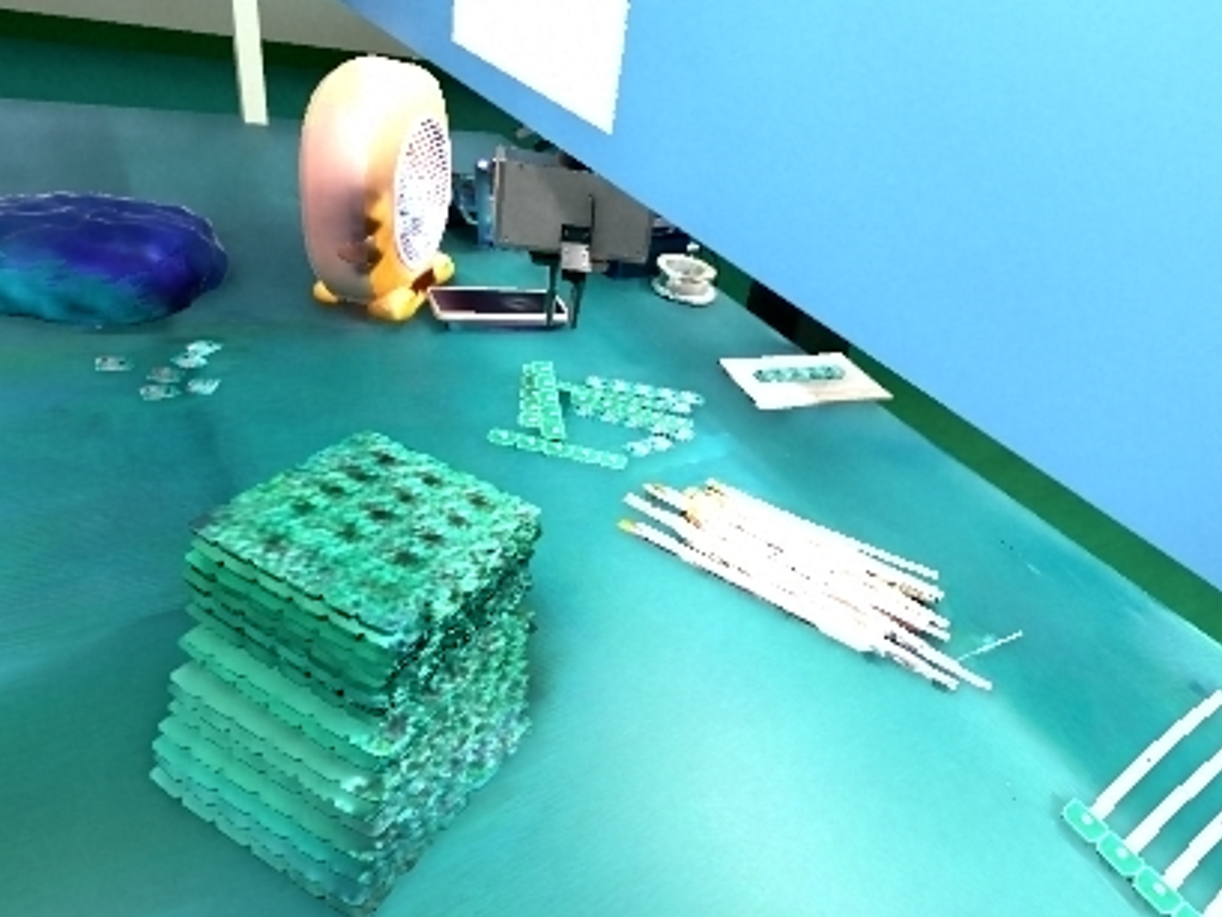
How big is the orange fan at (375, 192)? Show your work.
True size ≈ 29.2 cm
Edge pixels: (372, 57), (378, 319)
Size in pixels = √((378 - 372)² + (319 - 57)²) = 262 px
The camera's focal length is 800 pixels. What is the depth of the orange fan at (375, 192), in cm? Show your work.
Depth = focal length × true size / size in pixels = 800 × 29.2 / 262 = 89.2 cm
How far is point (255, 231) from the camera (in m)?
1.145
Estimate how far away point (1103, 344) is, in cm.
29.9
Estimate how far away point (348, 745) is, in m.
0.475
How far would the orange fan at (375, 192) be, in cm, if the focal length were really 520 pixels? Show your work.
Depth = focal length × true size / size in pixels = 520 × 29.2 / 262 = 58.0 cm
